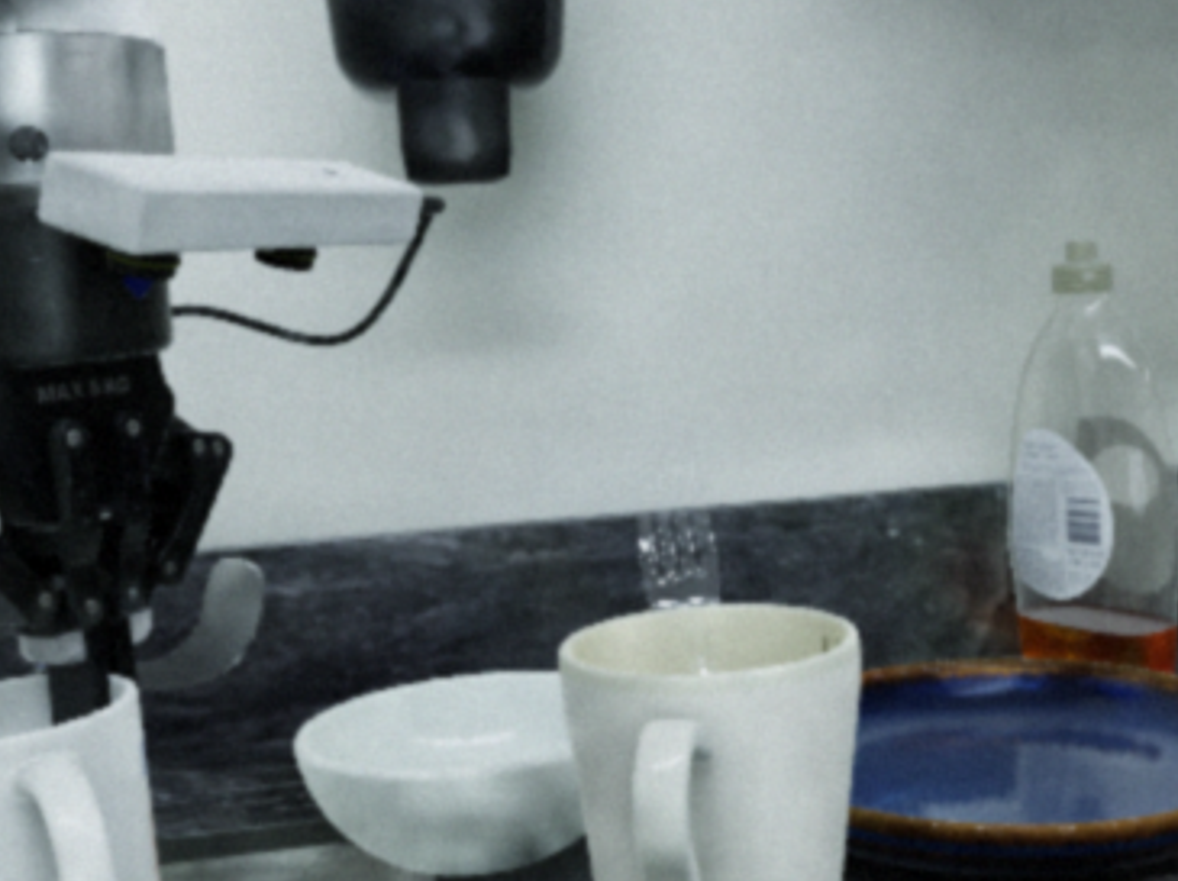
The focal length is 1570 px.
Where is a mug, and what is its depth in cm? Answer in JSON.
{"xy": [698, 805], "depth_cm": 45.2}
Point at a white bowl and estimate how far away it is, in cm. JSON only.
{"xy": [405, 756], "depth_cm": 66.3}
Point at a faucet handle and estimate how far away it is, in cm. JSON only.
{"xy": [237, 601], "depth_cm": 68.1}
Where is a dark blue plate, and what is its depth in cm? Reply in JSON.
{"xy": [953, 801], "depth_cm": 61.7}
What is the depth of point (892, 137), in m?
0.847
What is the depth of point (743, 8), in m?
0.827
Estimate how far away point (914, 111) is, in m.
0.849
